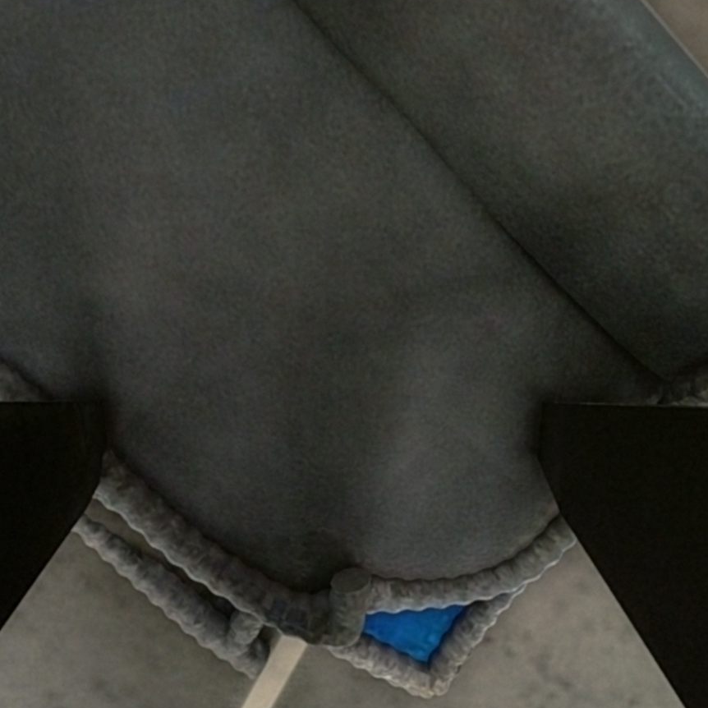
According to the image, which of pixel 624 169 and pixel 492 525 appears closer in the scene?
pixel 624 169

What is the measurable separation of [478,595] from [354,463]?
32mm

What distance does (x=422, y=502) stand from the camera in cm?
11.0

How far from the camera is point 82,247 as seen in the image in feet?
0.317

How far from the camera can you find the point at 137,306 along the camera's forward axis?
3.91 inches

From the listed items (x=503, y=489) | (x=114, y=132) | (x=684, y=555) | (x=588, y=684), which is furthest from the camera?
(x=588, y=684)

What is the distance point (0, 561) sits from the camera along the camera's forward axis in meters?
0.078

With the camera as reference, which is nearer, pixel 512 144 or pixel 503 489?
pixel 512 144

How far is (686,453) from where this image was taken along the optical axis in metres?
0.070

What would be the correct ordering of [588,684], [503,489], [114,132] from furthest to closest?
1. [588,684]
2. [503,489]
3. [114,132]

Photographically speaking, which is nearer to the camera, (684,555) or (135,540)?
(684,555)

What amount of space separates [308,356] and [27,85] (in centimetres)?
5.5

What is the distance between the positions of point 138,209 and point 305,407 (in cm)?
3.9

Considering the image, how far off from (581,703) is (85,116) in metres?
0.141

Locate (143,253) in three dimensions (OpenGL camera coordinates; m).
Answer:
(-0.031, 0.015, -0.097)

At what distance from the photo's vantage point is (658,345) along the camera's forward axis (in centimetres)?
9.8

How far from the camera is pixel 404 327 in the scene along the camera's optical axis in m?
0.102

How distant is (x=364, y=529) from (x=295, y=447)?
0.018m

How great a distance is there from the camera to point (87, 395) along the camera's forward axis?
10.4cm

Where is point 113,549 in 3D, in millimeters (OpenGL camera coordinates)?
(-45, -37, -122)

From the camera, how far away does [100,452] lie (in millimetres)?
103

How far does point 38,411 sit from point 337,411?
44 mm

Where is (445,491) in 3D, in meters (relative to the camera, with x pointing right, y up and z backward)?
(0.015, -0.023, -0.111)
